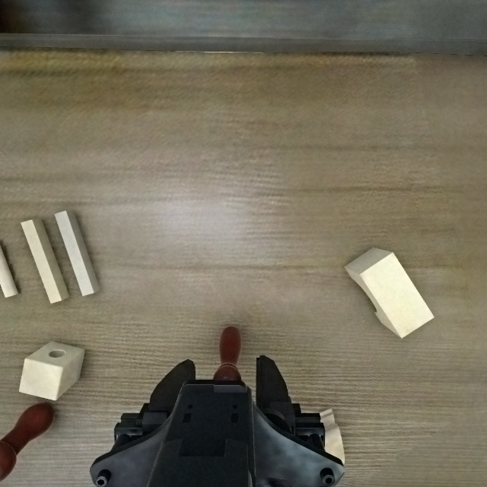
How far must you still advance to be level with the thick red wooden pin located at 33,427? I need it in mm. -> 37
Would the hand remain short of the slim red wooden pin located at 229,355 following a 30 millimeters forward move along its axis? -> no
What is the fingertip distance to the square wooden stick located at 65,227? I need it in mm. -> 168
